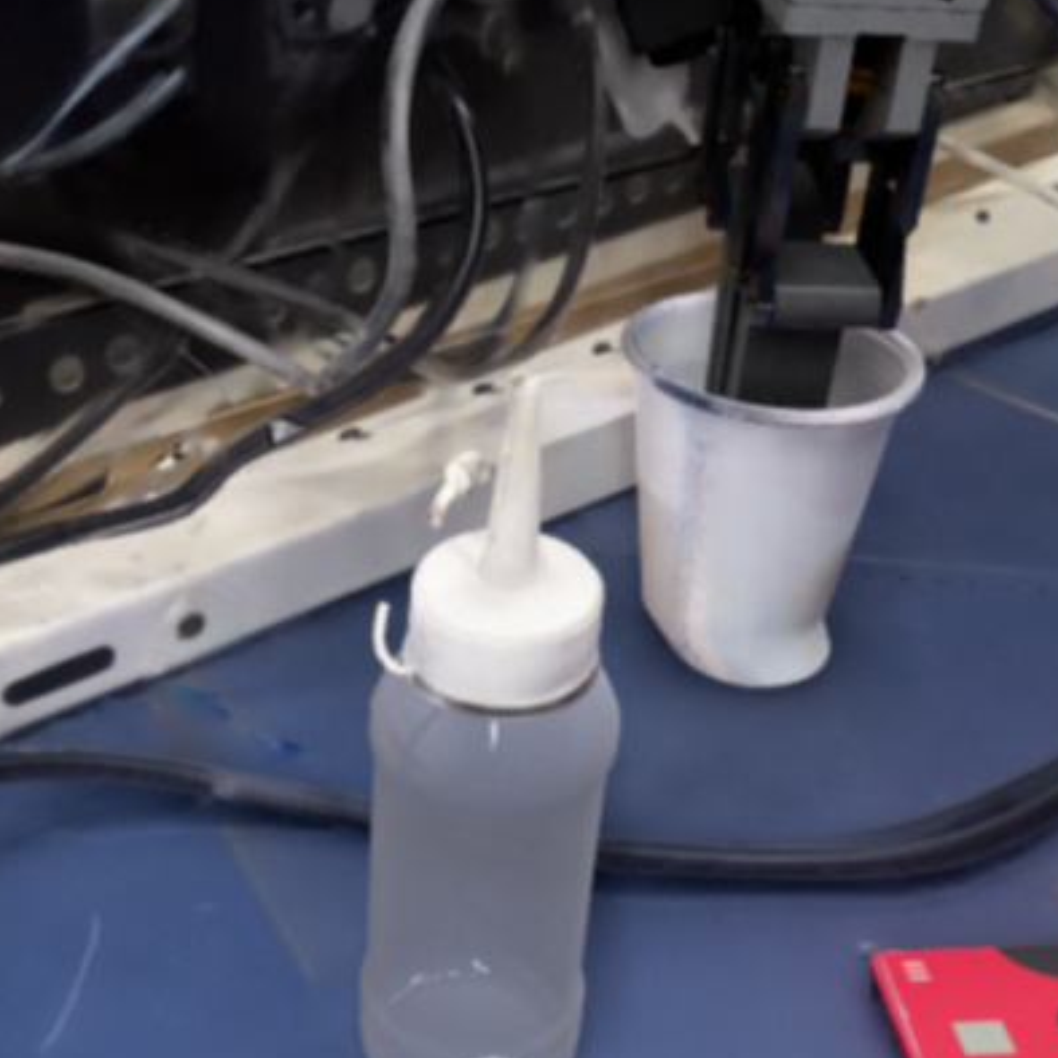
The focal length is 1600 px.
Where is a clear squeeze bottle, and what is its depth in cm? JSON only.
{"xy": [498, 973], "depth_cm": 28.6}
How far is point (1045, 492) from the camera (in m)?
0.524
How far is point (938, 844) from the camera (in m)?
0.363
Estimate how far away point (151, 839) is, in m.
0.372
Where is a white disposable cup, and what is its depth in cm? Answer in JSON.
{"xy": [712, 527], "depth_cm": 40.2}
